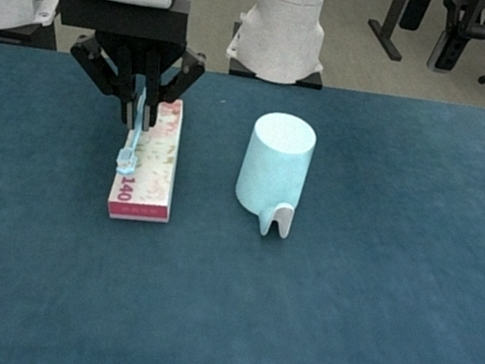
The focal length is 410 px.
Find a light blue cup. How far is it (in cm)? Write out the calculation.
Location: (281, 166)
Opposite edges: (259, 220), (290, 114)
Size in the image = sqrt((290 - 259)**2 + (220 - 114)**2) = 110 px
Physical size ~ 12.8 cm
Distance = focal length * physical size / size in the image = 410 * 12.8 / 110 = 47.7 cm
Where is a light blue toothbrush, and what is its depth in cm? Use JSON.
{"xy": [127, 159], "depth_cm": 39.1}
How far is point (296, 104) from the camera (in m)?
0.694
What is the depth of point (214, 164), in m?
0.539
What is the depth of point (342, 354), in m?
0.377
